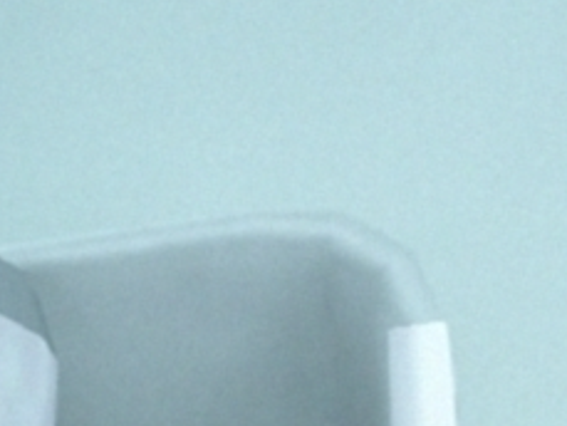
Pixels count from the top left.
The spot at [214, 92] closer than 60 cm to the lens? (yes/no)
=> Yes
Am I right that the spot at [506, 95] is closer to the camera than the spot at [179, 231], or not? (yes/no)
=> No
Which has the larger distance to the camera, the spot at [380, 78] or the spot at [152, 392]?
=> The spot at [380, 78]
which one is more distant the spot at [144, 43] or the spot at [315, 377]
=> The spot at [144, 43]
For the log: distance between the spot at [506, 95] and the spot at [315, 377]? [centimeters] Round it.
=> ~19 cm
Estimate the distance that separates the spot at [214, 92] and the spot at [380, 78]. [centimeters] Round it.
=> ~6 cm
